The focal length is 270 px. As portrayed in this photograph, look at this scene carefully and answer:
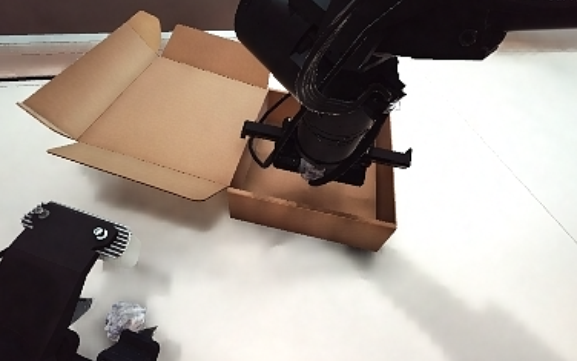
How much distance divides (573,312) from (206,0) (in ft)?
2.43

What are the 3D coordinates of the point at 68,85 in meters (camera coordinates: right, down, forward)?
(-0.250, -0.107, 0.294)

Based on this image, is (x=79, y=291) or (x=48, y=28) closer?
(x=79, y=291)

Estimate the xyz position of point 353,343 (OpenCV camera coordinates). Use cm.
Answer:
(6.4, 16.3, 27.7)

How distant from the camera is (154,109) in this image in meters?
0.34

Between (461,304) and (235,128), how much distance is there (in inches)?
13.19

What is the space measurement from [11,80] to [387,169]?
653mm

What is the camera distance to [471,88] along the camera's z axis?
23.50 inches

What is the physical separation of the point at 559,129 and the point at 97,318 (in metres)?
0.78

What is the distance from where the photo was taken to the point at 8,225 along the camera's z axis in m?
0.30

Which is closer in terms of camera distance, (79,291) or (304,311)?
(79,291)

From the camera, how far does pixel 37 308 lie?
0.464 feet

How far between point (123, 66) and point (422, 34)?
0.38 meters

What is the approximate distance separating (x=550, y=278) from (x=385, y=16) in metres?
0.40

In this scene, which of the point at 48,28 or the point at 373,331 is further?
the point at 48,28

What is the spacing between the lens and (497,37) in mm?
108

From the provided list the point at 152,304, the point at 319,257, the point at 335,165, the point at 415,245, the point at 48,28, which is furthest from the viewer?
the point at 48,28

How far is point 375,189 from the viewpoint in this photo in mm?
397

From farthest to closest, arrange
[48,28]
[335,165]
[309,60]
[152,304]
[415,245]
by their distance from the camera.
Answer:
[48,28] → [415,245] → [152,304] → [335,165] → [309,60]

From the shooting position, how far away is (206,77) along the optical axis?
402mm

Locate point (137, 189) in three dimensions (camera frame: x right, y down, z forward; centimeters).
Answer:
(-20.4, 1.3, 35.5)

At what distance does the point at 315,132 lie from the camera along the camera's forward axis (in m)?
0.21

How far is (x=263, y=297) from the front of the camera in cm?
29.3
